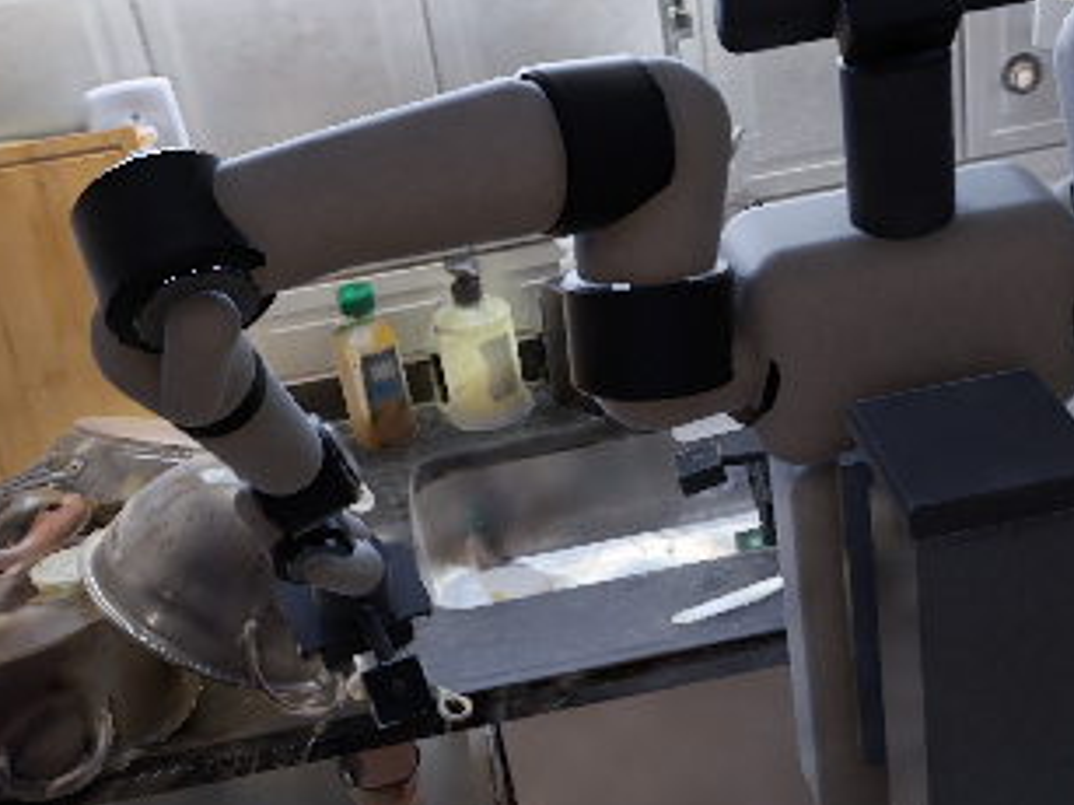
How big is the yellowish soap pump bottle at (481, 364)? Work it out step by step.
True size ≈ 12.5 cm
Edge pixels: (469, 304), (494, 430)
Apparent size = √((494 − 469)² + (430 − 304)²) = 128 px
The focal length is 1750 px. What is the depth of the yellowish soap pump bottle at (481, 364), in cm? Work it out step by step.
Distance from the camera = focal length × true size / apparent size = 1750 × 12.5 / 128 = 170.9 cm
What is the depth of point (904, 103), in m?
0.908
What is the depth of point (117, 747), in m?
1.349
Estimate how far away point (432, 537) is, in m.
1.745
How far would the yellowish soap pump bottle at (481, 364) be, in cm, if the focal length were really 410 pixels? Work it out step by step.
Distance from the camera = focal length × true size / apparent size = 410 × 12.5 / 128 = 40.0 cm
